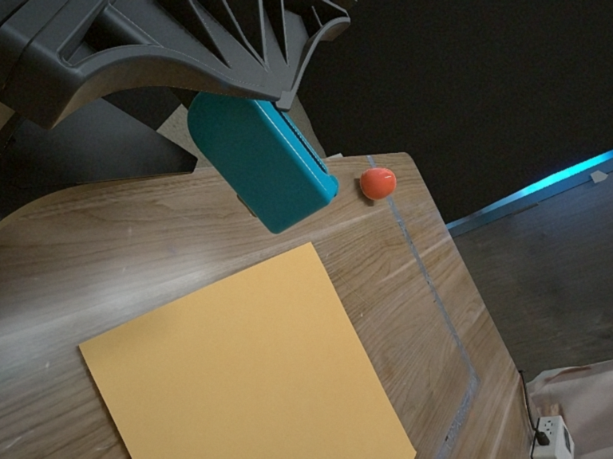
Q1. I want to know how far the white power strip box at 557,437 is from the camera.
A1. Around 778 millimetres

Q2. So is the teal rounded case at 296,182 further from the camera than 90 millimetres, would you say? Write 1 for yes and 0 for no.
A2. 1

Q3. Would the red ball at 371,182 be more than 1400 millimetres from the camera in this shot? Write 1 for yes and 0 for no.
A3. 0

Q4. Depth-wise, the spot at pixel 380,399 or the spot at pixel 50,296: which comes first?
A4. The spot at pixel 50,296

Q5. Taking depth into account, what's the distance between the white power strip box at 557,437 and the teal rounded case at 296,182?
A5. Around 864 millimetres

